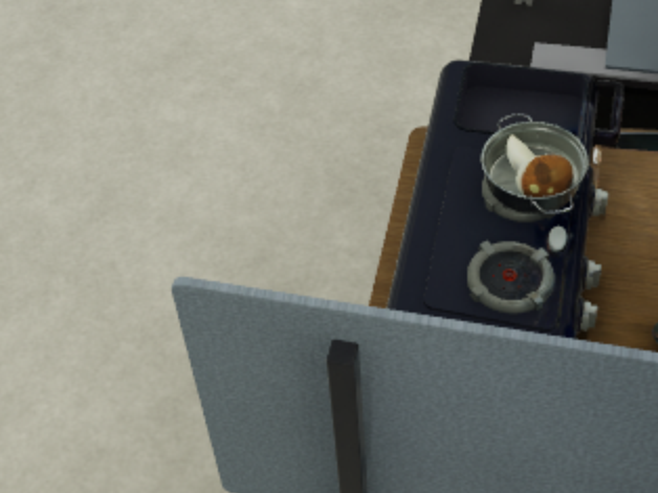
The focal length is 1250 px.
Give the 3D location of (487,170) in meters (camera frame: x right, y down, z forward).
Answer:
(0.154, -0.074, 1.243)

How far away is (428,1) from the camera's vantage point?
2501 mm

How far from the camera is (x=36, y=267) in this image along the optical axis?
215.4 cm

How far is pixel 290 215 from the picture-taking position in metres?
2.195

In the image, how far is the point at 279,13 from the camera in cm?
250.4

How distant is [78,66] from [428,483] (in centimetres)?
153.5

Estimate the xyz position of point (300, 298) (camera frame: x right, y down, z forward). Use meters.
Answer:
(-0.022, 0.040, 0.962)

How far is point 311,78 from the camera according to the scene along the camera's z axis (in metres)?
2.391

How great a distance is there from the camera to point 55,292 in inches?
83.46

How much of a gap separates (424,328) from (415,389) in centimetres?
9.2

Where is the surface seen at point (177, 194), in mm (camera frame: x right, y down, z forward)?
(-274, -94, 2237)

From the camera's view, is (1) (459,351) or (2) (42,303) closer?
(1) (459,351)

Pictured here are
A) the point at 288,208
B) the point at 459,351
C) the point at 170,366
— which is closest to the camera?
the point at 459,351

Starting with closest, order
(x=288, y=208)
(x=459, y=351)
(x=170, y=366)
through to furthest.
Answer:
(x=459, y=351) → (x=170, y=366) → (x=288, y=208)

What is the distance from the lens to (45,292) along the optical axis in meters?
2.121

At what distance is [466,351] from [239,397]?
0.237 metres

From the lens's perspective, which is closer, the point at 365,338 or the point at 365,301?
the point at 365,338

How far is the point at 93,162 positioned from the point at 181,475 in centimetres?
67.0

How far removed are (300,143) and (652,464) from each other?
4.420 feet

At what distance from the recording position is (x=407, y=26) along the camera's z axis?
246.1 centimetres

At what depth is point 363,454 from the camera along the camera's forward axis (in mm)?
1114

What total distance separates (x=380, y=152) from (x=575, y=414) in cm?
131.2

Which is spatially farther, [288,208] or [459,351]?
[288,208]
